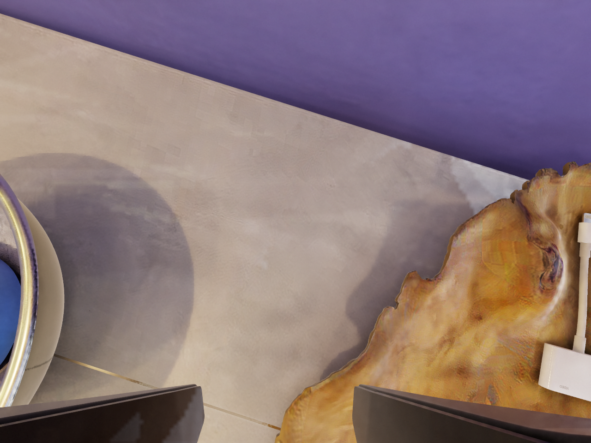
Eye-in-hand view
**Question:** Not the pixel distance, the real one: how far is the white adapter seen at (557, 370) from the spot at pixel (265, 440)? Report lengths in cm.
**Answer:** 18.4 centimeters

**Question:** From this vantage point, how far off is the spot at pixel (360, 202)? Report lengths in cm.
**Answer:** 21.8 centimeters

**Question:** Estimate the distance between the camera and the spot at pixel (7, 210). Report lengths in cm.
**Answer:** 12.5 centimeters

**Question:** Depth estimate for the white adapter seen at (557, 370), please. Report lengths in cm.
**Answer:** 17.6 centimeters

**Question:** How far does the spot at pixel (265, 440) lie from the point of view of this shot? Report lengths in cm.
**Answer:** 17.6 centimeters

